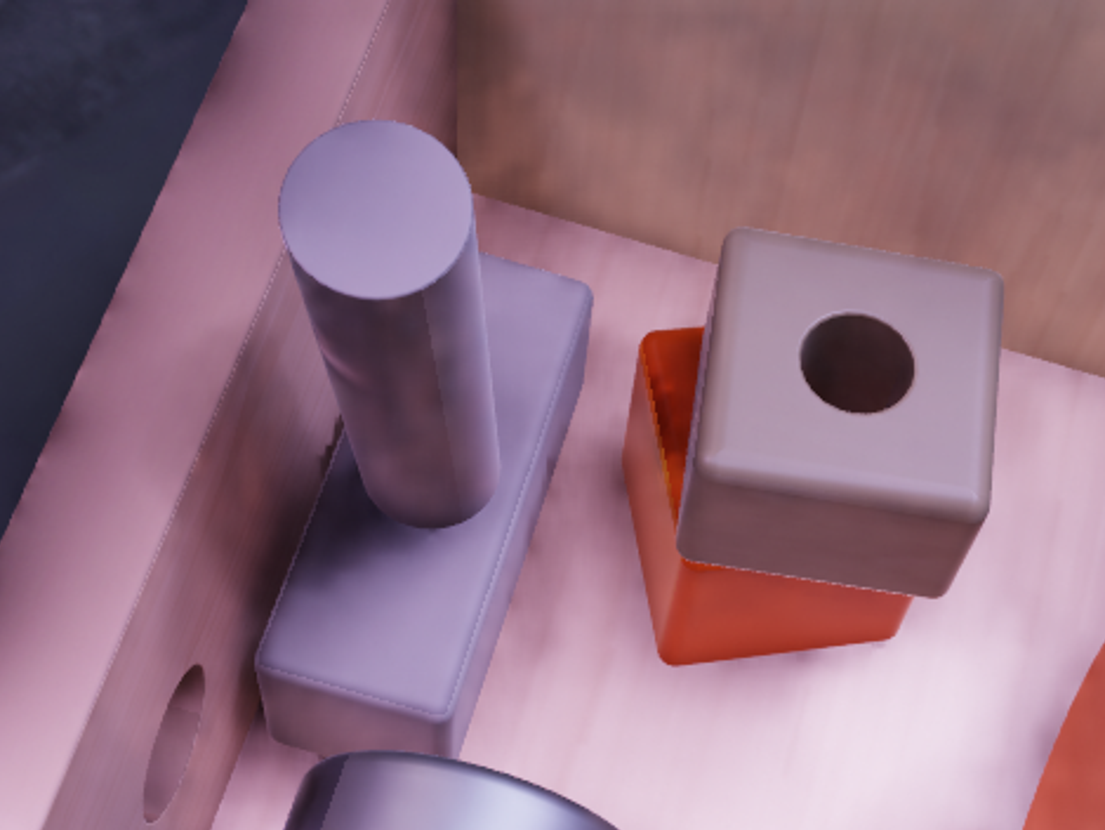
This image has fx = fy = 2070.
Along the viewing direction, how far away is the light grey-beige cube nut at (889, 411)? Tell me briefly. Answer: 0.200 m, roughly.
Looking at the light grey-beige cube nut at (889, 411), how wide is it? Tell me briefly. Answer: That'd be about 0.029 m.
